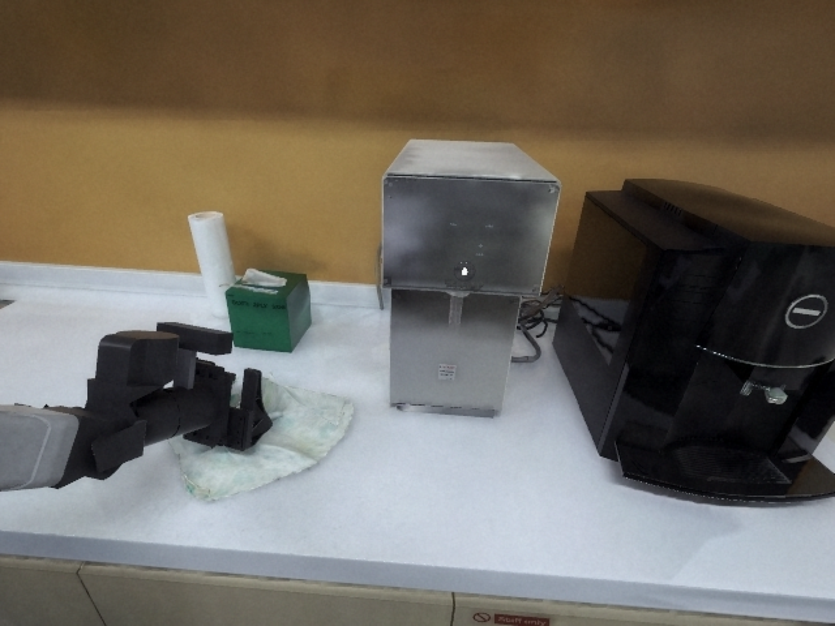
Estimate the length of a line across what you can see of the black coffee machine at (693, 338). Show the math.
Real size ≈ 43.3 cm
Edge pixels: (693, 182), (693, 494)
Apparent size = 494 − 182 = 312 px
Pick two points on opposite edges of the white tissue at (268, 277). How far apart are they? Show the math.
Real size ≈ 7.9 cm
Edge pixels: (244, 275), (286, 280)
Apparent size = √((286 − 244)² + (280 − 275)²) = 42 px
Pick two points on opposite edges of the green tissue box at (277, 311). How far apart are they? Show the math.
Real size ≈ 15.5 cm
Edge pixels: (228, 311), (310, 311)
Apparent size = 310 − 228 = 82 px
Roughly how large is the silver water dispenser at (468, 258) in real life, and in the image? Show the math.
Real size ≈ 40.5 cm
Edge pixels: (462, 415), (473, 142)
Apparent size = √((473 − 462)² + (415 − 142)²) = 273 px
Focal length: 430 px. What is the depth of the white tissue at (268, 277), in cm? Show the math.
Distance = focal length × real size ÷ apparent size = 430 × 7.9 ÷ 42 = 80.9 cm
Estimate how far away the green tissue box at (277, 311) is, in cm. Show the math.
Distance = focal length × real size ÷ apparent size = 430 × 15.5 ÷ 82 = 81.3 cm
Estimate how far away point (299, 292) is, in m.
0.830
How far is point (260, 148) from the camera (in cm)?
87.5
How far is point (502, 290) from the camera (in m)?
0.479
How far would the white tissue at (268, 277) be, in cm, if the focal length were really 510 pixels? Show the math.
Distance = focal length × real size ÷ apparent size = 510 × 7.9 ÷ 42 = 95.9 cm
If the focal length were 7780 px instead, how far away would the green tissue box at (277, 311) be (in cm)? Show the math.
Distance = focal length × real size ÷ apparent size = 7780 × 15.5 ÷ 82 = 1470.6 cm
